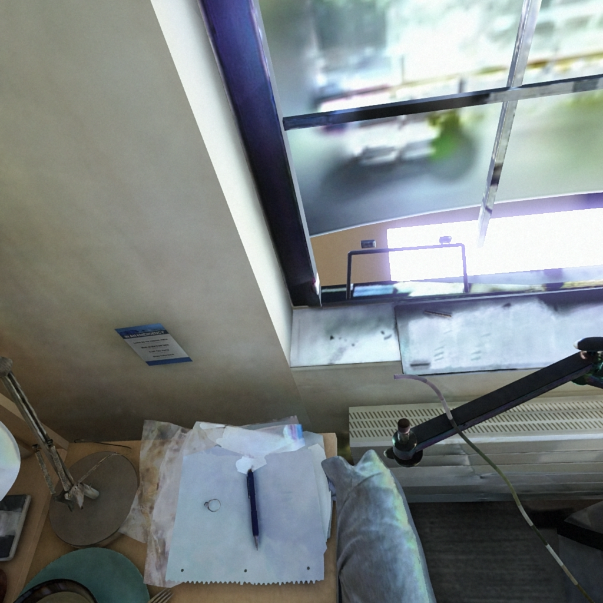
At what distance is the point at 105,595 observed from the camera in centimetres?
85.8

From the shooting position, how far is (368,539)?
70.4 centimetres

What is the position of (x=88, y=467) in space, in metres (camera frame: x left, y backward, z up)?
(0.422, -0.983, -0.327)

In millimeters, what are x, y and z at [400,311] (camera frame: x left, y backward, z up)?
(-215, -1084, -22)

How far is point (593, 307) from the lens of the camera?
1.01 metres

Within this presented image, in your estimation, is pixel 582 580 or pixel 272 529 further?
pixel 582 580

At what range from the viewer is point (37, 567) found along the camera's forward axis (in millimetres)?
912

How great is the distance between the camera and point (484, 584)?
143.2 cm

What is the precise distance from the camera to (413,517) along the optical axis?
1.57 meters

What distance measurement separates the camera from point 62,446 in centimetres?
103.5

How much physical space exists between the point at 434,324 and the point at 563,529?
2.623 ft

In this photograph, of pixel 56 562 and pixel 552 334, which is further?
pixel 552 334

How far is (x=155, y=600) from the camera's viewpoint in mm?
845

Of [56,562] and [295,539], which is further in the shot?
[56,562]

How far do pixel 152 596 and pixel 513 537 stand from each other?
1.11 metres

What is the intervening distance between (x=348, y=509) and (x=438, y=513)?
950 mm

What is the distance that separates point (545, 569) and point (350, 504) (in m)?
1.03
